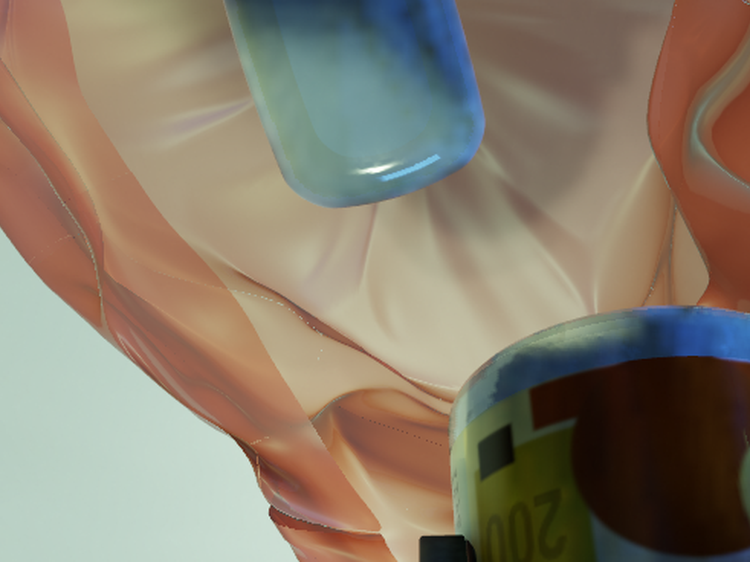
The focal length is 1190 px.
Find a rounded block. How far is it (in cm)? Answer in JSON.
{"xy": [355, 109], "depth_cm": 21.9}
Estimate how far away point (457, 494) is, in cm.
16.4
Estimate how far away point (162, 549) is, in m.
0.34
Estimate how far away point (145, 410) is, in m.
0.33
